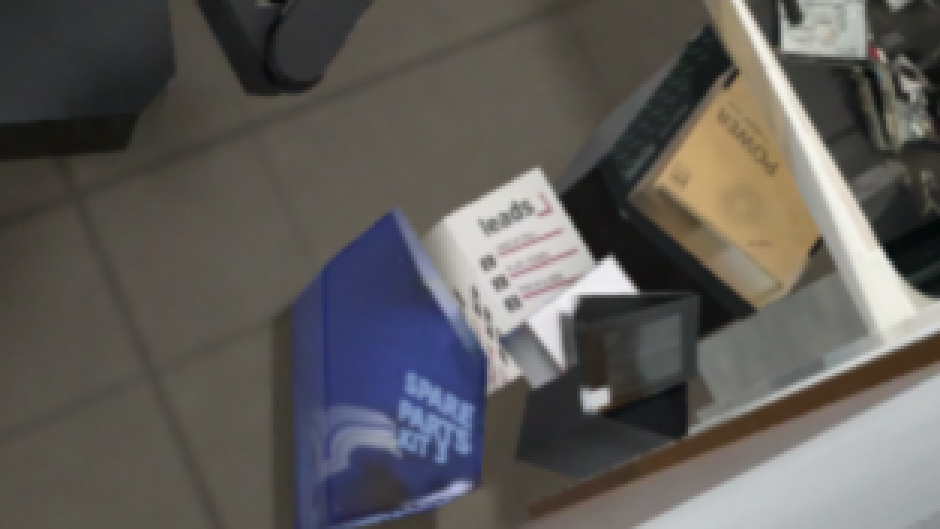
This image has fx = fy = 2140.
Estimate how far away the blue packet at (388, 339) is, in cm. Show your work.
Actual span ~ 44.6 cm
Opposite edges: (386, 216), (391, 519)
Span in pixels = sqrt((391 - 386)**2 + (519 - 216)**2) = 303 px
Depth = focal length * actual span / span in pixels = 2140 * 44.6 / 303 = 315.0 cm
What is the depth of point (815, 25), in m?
2.959
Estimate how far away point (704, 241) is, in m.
3.025
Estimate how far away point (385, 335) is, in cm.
316.7
